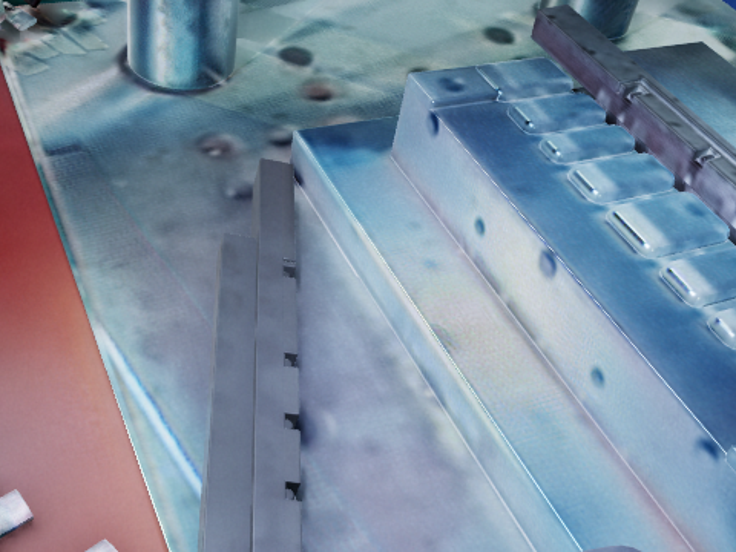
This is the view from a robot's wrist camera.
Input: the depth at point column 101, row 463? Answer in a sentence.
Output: Point column 101, row 463 is at a depth of 23.5 cm.
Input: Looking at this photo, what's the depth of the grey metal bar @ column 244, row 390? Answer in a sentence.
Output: From where the picture was taken, the grey metal bar @ column 244, row 390 is about 24.5 cm away.
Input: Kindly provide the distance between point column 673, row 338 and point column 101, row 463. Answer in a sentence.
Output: The vector from point column 673, row 338 to point column 101, row 463 has a length of 14.5 cm.
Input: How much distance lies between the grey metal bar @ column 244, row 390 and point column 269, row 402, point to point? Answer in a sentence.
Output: Going straight from the grey metal bar @ column 244, row 390 to point column 269, row 402 covers 0.9 cm.
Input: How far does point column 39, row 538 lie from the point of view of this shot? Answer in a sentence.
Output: The estimated depth of point column 39, row 538 from the camera is 21.8 cm.
